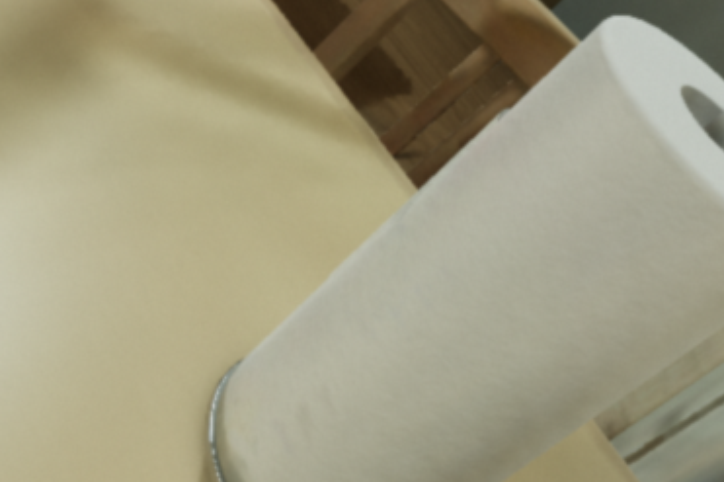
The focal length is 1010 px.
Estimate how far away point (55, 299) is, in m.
0.501
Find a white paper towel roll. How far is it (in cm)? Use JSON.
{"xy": [438, 326], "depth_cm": 41.1}
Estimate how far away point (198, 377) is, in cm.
52.7
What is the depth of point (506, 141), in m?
0.409
